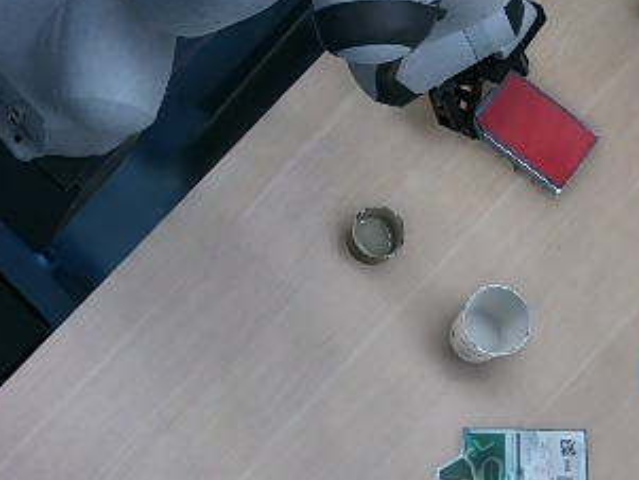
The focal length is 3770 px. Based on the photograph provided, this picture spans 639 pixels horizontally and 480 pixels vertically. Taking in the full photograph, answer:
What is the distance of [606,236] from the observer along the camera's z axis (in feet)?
13.146

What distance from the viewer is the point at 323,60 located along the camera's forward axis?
398.5cm

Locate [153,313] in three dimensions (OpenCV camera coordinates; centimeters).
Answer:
(-17.0, 7.5, 389.0)

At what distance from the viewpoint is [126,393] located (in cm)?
386.6

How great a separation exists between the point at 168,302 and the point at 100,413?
0.137 m

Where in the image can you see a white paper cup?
(508, 317)

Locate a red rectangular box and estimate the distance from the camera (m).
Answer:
(516,122), 3.993 m

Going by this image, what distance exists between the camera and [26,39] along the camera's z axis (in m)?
3.803

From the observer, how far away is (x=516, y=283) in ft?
13.044

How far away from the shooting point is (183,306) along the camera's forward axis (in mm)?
3898

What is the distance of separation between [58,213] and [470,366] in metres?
0.474

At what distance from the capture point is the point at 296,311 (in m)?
3.921

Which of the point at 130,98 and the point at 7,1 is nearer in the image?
the point at 130,98

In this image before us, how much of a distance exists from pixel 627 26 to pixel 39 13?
2.174 ft

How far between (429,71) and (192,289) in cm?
38.0

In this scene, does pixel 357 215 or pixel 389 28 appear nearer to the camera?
pixel 389 28

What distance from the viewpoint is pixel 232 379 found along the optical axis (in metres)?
3.892

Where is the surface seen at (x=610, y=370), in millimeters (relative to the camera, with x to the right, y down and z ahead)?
(308, 138, 3976)

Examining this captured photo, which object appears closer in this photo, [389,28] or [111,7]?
[389,28]
